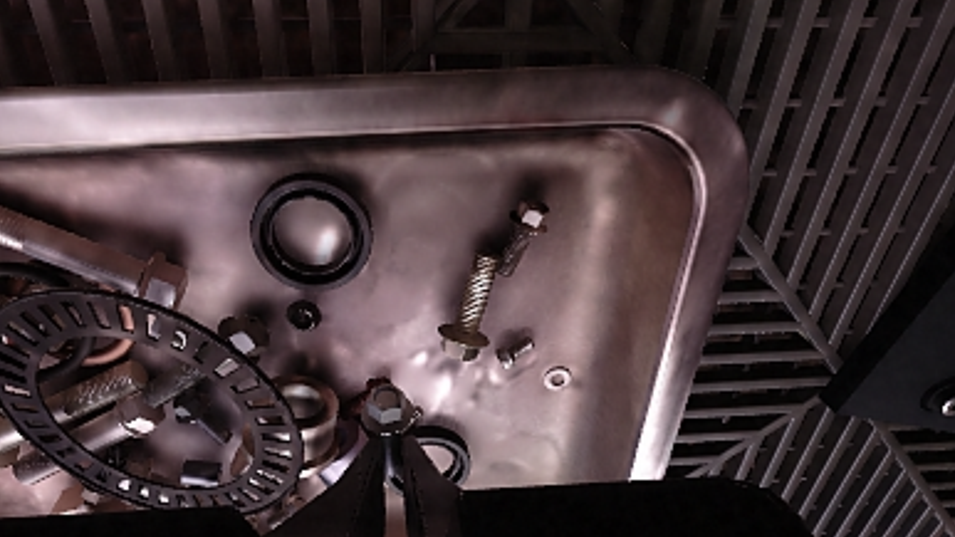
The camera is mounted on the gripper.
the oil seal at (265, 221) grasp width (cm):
3.4
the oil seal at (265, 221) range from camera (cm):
16.2
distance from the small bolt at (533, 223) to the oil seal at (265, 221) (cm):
7.5
